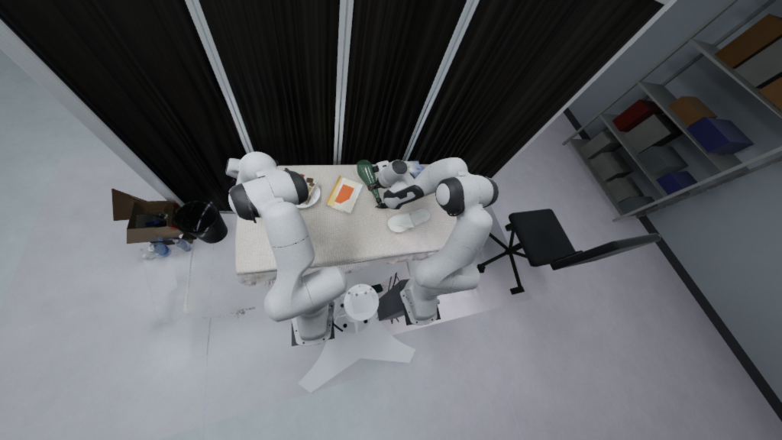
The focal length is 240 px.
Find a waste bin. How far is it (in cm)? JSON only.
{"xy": [205, 214], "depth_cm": 173.7}
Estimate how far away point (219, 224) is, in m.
1.651
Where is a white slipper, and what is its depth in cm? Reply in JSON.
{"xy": [395, 221], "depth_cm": 136.7}
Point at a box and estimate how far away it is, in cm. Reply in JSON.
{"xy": [166, 220], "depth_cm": 150.6}
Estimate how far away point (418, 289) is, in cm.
106.6
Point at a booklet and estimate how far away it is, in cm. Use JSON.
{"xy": [349, 208], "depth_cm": 133.5}
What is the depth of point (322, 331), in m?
0.978
